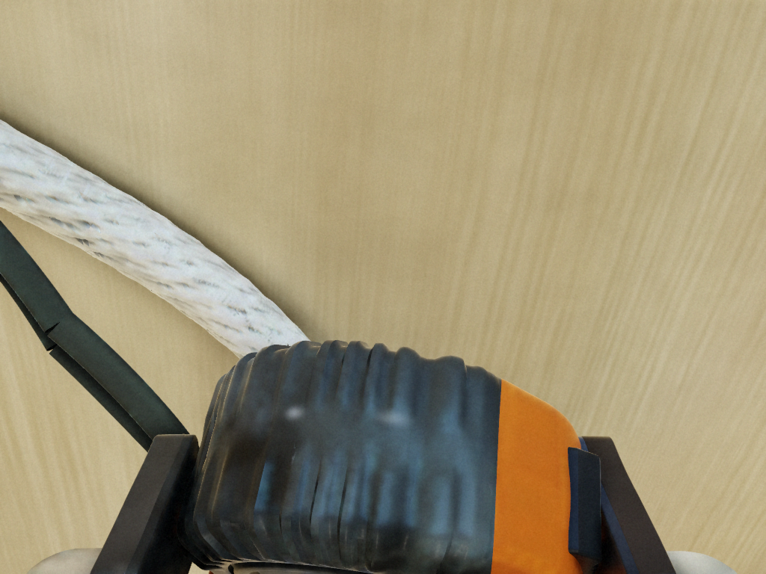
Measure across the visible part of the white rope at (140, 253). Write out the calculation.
Physical span ≈ 1.8 cm
Opposite edges: (126, 276), (164, 216)
Apparent span = sqrt((164 - 126)^2 + (276 - 216)^2) = 71 px
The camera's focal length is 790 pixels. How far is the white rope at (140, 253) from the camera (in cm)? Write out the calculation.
Distance from the camera = focal length * physical span / apparent span = 790 * 1.8 / 71 = 20.0 cm
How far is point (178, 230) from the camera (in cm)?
20.4
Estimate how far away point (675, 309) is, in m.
0.255
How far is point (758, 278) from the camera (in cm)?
25.1
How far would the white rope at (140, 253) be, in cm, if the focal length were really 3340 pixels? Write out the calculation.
Distance from the camera = focal length * physical span / apparent span = 3340 * 1.8 / 71 = 84.7 cm
